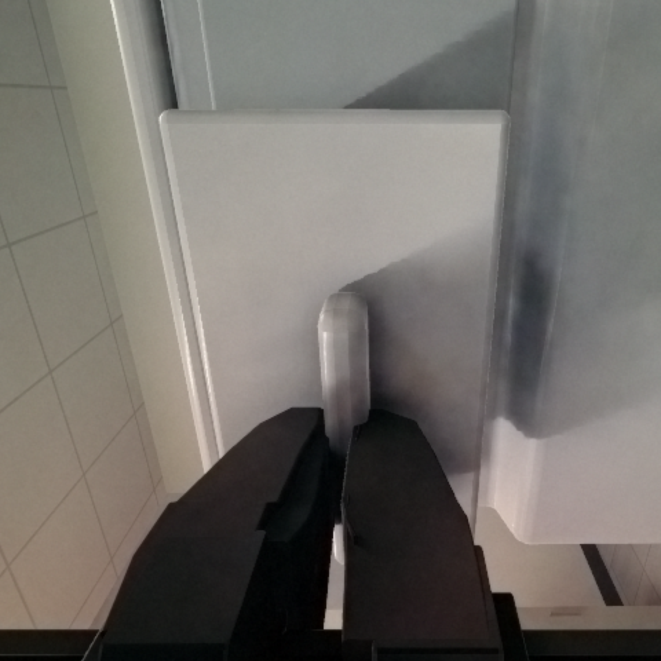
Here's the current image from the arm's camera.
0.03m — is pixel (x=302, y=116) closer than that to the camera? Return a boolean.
false

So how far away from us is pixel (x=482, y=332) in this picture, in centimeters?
8.4cm

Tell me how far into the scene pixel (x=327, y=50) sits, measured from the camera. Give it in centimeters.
12.0cm

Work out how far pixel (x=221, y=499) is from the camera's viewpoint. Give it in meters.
0.064m

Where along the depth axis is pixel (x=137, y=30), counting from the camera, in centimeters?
12.4cm

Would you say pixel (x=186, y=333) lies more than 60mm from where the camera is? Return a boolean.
true

